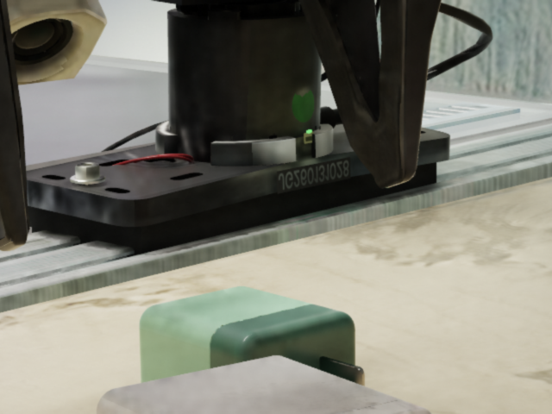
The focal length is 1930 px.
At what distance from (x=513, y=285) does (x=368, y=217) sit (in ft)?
0.491

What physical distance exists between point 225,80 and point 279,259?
101 mm

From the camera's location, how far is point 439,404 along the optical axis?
1.718 ft

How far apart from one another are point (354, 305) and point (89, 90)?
0.520m

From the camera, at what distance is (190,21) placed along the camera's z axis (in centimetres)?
77.0

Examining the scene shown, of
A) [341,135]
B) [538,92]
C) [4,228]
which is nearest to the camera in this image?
[4,228]

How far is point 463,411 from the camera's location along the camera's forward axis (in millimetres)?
517

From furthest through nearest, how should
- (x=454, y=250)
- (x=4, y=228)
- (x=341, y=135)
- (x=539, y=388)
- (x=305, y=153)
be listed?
(x=341, y=135) → (x=305, y=153) → (x=454, y=250) → (x=539, y=388) → (x=4, y=228)

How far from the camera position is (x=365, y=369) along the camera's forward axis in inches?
21.94

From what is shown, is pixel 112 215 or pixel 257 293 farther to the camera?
pixel 112 215

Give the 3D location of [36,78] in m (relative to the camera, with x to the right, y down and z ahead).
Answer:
(-0.065, -0.035, 0.525)

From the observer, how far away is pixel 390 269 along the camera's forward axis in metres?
0.680

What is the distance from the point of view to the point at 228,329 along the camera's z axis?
1.645 ft

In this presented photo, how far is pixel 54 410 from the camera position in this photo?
521 mm

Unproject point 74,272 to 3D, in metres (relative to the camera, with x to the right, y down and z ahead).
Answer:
(-0.072, 0.023, 0.687)

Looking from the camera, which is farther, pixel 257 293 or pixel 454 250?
pixel 454 250

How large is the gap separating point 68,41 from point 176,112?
263mm

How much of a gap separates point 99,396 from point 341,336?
0.071 meters

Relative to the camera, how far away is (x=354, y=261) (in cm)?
69.2

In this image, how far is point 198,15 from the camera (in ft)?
2.551

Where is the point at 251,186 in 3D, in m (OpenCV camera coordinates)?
(-0.010, -0.008, 0.756)

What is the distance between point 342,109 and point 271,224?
295 mm

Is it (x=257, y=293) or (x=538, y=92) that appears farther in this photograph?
(x=538, y=92)
